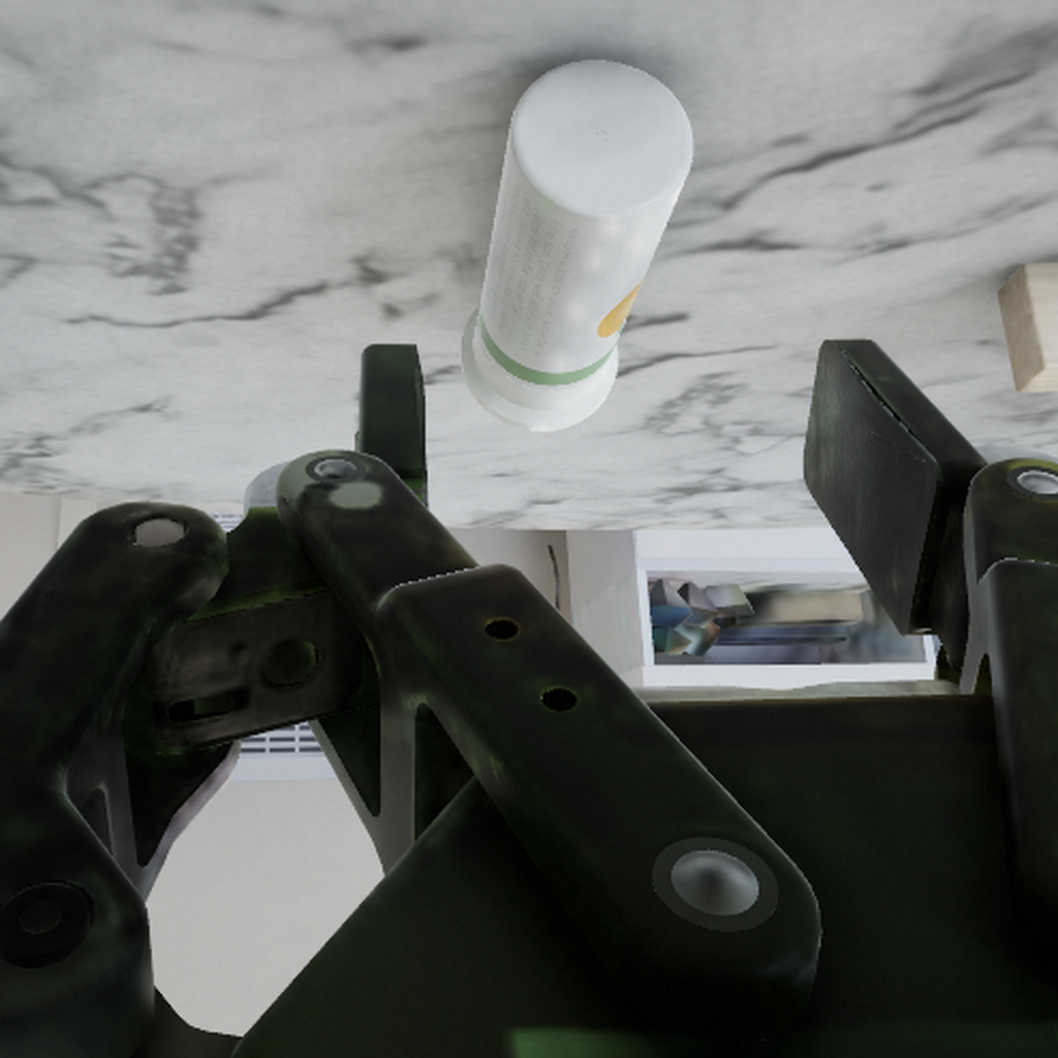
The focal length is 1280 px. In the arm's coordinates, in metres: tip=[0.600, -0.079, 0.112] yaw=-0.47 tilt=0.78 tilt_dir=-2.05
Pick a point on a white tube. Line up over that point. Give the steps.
White tube: pixel (603, 176)
Going straight down, the gripper lands at: (579, 21)
Error right in the picture: about 0.003 m
Error up in the picture: about -0.008 m
Picture right, in the arm's axes = (cos(yaw), sin(yaw)) = (cos(-0.47), sin(-0.47)) = (0.892, -0.453)
Picture up, in the arm's axes = (-sin(yaw), cos(yaw)) = (0.453, 0.892)
Move = error right * picture right + error up * picture up = 0.003 * (0.892, -0.453) + (-0.008) * (0.453, 0.892) = (-0.001, -0.008) m
Target = tip + move = (0.600, -0.079) + (-0.001, -0.008) = (0.599, -0.087) m
Distance to move = sqrt((-0.001)^2 + (-0.008)^2) = 0.008 m
Lined up already (within 0.02 m)? 0.008 < 0.02, so yes
